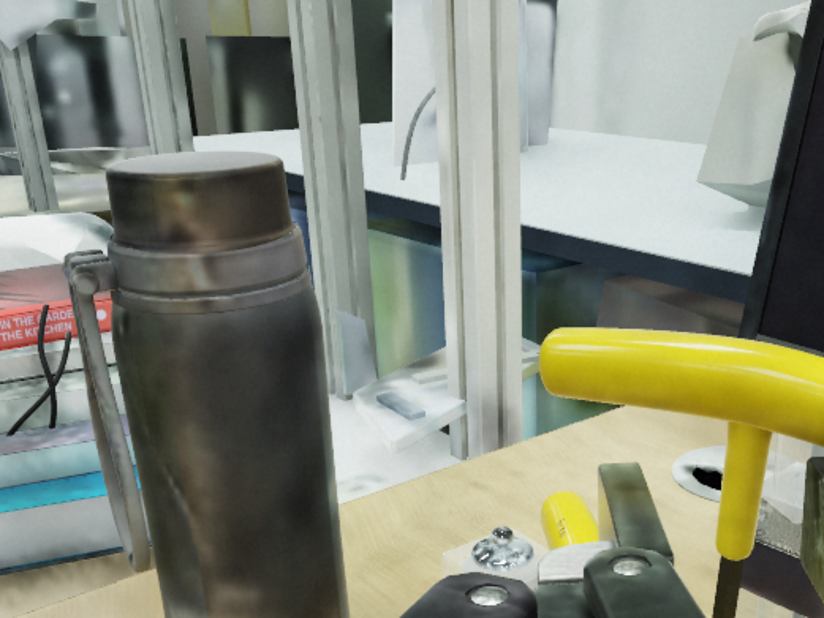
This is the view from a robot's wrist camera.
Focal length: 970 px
Question: Tell me the end-effector-frame translation to pixel [157, 280]. Reply in plain English.
Answer: The move is 16.8 centimetres left, 0.2 centimetres up and 19.9 centimetres forward.

Question: What's the distance to the large dark grey bottle seen at [257, 422] from the camera position? Reply in plain English.
Answer: Roughly 38.1 centimetres.

Question: So is the large dark grey bottle seen at [257, 422] left of the fingers, or right of them? Reply in plain English.
Answer: Pretty sure it's left.

